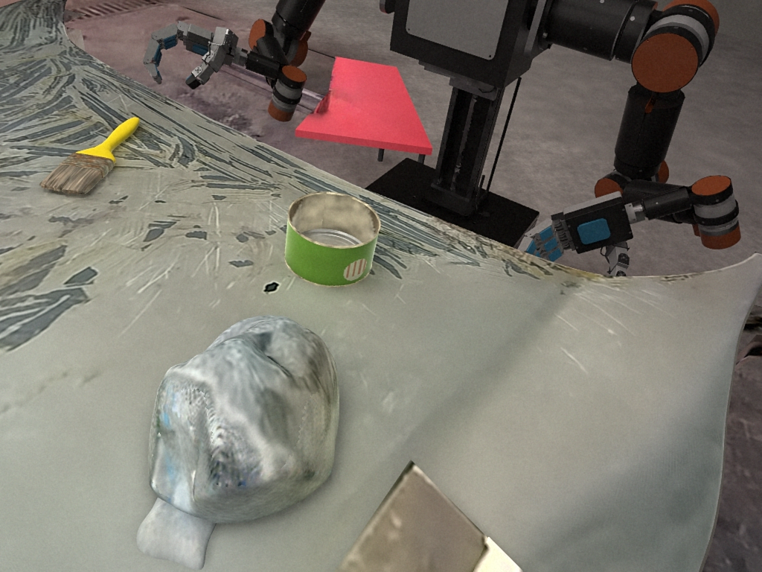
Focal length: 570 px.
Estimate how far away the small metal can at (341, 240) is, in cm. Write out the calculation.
Actual size: about 9.6 cm
Endpoints: (286, 235), (376, 244)
Size in pixels = sqrt((376 - 286)^2 + (244 - 235)^2) = 90 px
Depth = focal length * actual size / size in pixels = 570 * 9.6 / 90 = 60.8 cm
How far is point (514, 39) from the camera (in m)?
1.230
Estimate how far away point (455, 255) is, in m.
0.700
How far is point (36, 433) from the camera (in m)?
0.439
